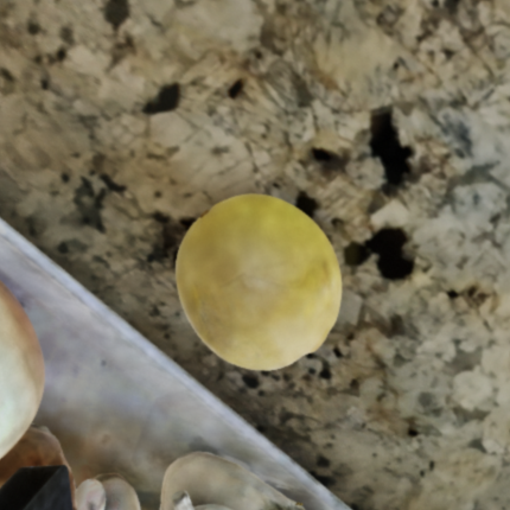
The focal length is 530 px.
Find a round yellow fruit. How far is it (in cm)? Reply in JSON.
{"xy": [231, 265], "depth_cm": 16.6}
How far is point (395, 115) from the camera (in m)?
0.195
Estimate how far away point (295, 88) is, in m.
0.197
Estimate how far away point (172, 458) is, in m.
0.250
